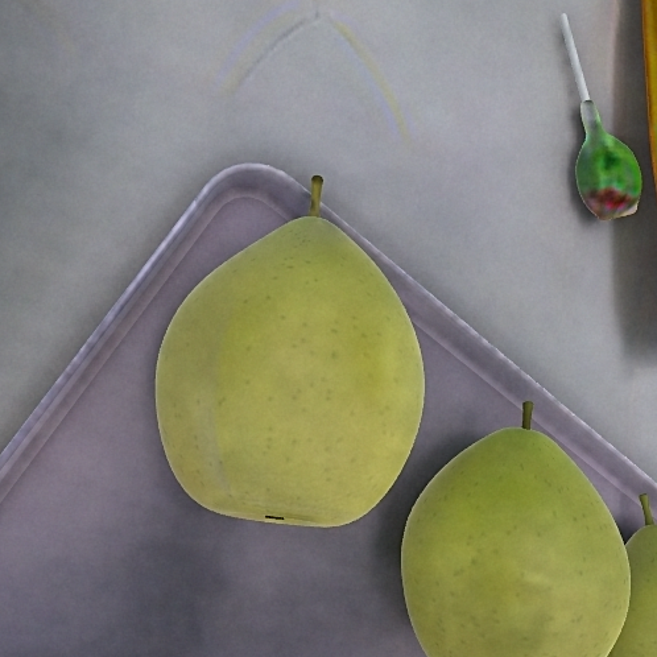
The pale yellow pear at x=322, y=354: more than 0.3 metres from the lens or not? (yes/no) Answer: No.
Depth check: which is nearer the camera, the surface at x=377, y=424 or the green wrapped lollipop at x=596, y=181? Answer: The surface at x=377, y=424.
closest to cam between the surface at x=344, y=517 and the surface at x=656, y=164? Answer: The surface at x=344, y=517.
How far does the camera sit from the surface at x=417, y=404? Answer: Approximately 0.174 metres.
Estimate how far from the lens the surface at x=379, y=451 is. Answer: Approximately 0.162 metres.
Please tell me the depth of the surface at x=38, y=616 as seen from the camera. Answer: Approximately 0.201 metres.
In this picture, how far from the camera is the surface at x=318, y=368? Answer: Approximately 0.153 metres.
How far from the green wrapped lollipop at x=596, y=181 is the pale yellow pear at x=322, y=354? Answer: Approximately 0.165 metres.
